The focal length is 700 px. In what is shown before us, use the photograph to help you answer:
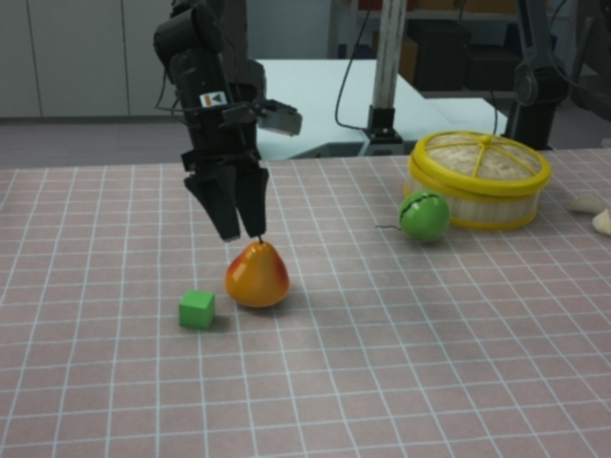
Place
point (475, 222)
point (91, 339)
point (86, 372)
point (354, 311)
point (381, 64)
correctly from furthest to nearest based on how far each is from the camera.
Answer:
point (381, 64)
point (475, 222)
point (354, 311)
point (91, 339)
point (86, 372)

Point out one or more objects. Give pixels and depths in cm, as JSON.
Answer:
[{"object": "white dumpling", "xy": [595, 207], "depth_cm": 115.0}, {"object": "green toy fruit", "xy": [414, 213], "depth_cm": 100.4}, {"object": "orange pear", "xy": [265, 282], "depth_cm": 84.3}, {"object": "woven steamer lid", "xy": [457, 154], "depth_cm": 110.3}, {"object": "green cube", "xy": [198, 304], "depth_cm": 81.6}]

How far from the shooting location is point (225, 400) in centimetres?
72.7

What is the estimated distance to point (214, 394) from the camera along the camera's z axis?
73.4cm

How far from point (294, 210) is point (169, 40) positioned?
408 mm

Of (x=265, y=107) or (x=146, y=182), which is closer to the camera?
(x=265, y=107)

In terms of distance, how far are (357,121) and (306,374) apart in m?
0.831

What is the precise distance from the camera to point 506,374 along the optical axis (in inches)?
31.11

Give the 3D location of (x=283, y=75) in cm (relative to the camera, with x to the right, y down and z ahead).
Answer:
(-5.6, -38.4, 174.9)

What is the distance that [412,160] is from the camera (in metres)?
1.141

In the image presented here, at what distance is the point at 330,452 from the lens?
672 millimetres

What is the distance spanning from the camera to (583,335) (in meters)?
0.864

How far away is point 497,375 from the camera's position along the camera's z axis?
0.788 m

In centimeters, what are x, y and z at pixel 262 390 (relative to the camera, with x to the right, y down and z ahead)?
(-4.6, 17.2, 74.3)

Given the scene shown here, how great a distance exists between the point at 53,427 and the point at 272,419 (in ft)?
0.699

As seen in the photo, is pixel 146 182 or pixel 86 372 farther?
pixel 146 182

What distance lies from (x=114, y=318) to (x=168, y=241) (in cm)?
18.8

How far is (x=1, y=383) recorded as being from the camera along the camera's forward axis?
72.9 cm
